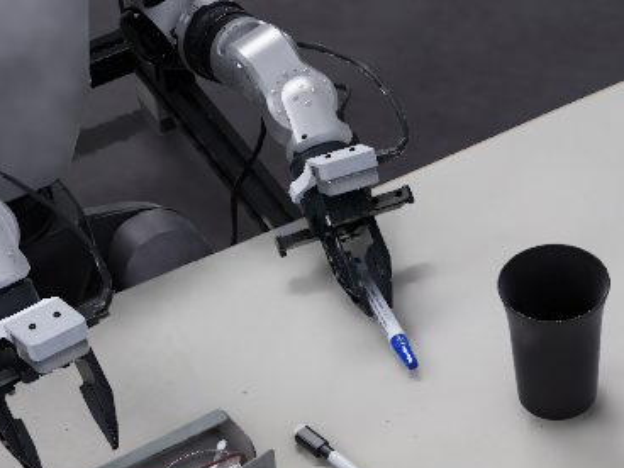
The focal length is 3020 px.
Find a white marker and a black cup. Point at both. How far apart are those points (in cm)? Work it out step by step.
White marker: pixel (311, 441), depth ≈ 230.2 cm
Black cup: pixel (570, 304), depth ≈ 232.1 cm
Difference across the image ≈ 22.4 cm
Depth difference = 232.1 - 230.2 = 1.9 cm
Straight-line distance = sqrt(difference across the image^2 + depth difference^2) = sqrt(22.4^2 + 1.9^2) = 22.5 cm
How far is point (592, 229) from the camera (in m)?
2.473
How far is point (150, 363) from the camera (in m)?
2.378
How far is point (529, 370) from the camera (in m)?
2.291
